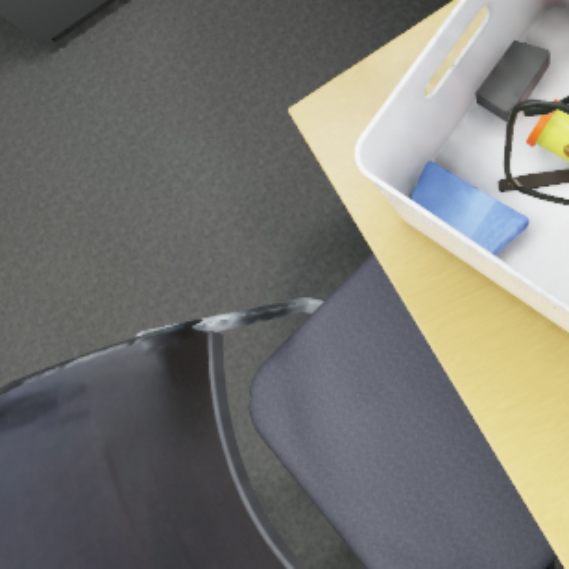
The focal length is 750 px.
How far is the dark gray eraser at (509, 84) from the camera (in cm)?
71.3
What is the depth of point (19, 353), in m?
1.967
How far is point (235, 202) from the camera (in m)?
1.929
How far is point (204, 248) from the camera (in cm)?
191.6
